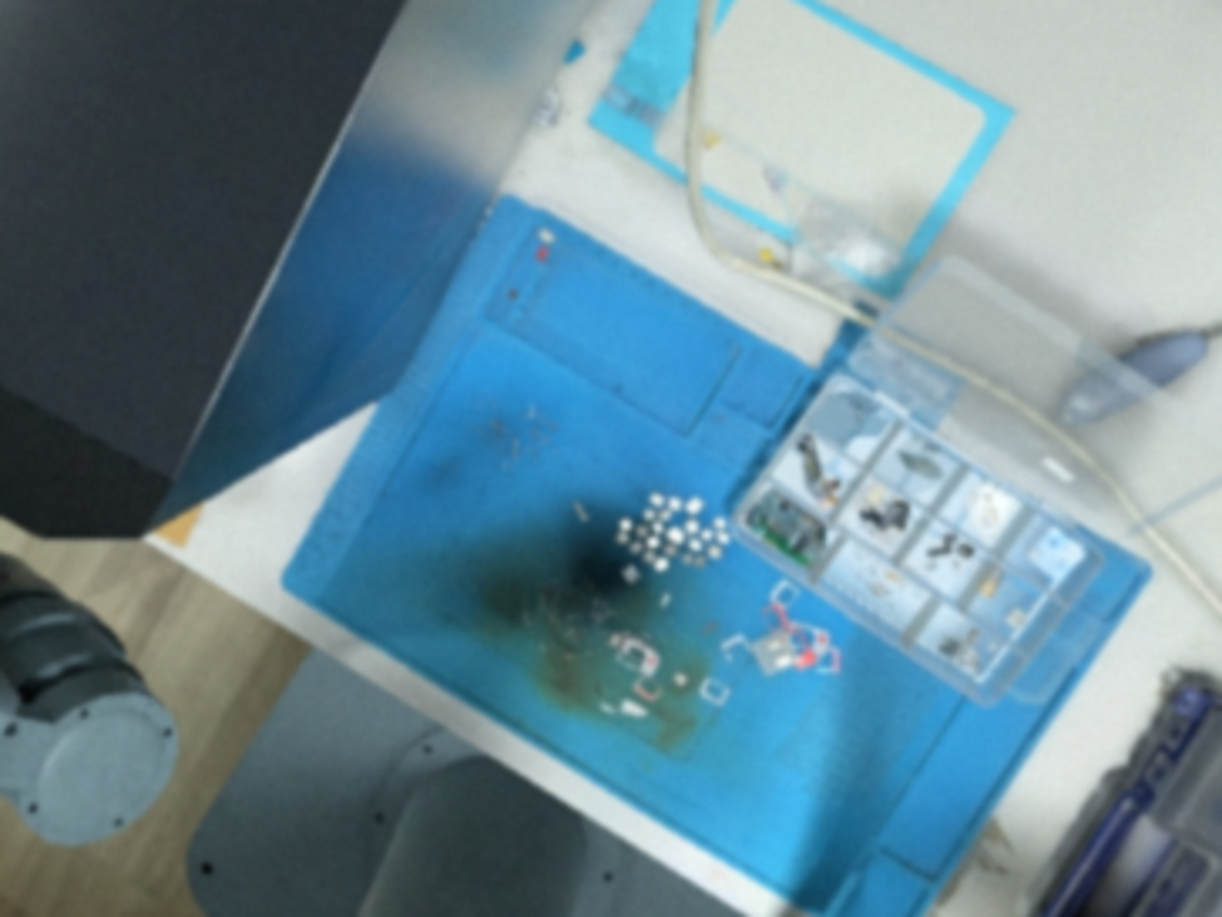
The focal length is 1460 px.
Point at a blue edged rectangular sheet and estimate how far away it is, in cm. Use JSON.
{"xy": [834, 102], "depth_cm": 86.5}
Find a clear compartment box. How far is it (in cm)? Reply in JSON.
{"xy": [1042, 589], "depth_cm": 83.6}
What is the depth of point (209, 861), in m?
1.457
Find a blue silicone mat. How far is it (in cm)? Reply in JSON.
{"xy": [918, 757], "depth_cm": 89.9}
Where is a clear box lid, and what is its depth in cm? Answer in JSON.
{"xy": [938, 344], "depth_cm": 80.4}
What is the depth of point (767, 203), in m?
0.876
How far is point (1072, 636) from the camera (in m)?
0.878
